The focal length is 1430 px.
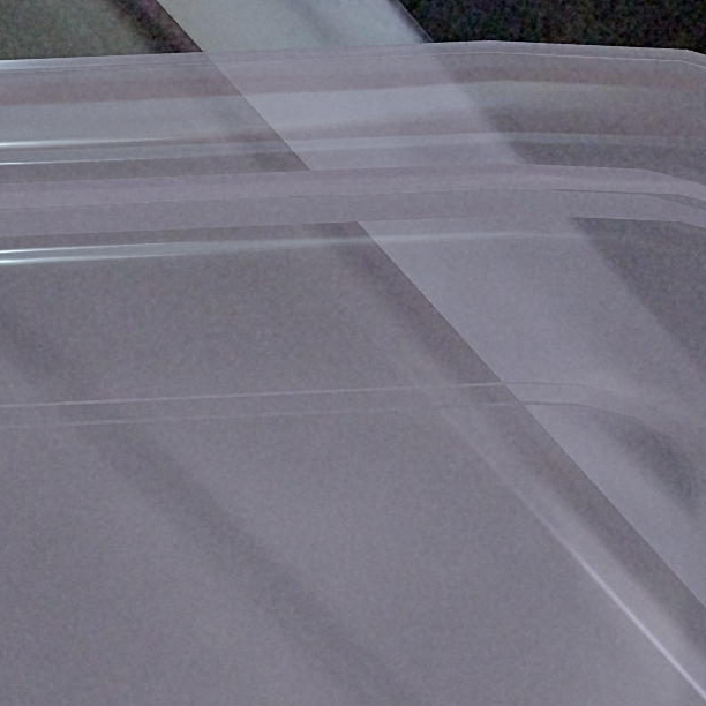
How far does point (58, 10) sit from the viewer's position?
7.09 inches

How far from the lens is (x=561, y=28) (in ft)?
0.961

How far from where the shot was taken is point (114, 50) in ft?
0.598

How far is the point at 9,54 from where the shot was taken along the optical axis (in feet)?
0.600
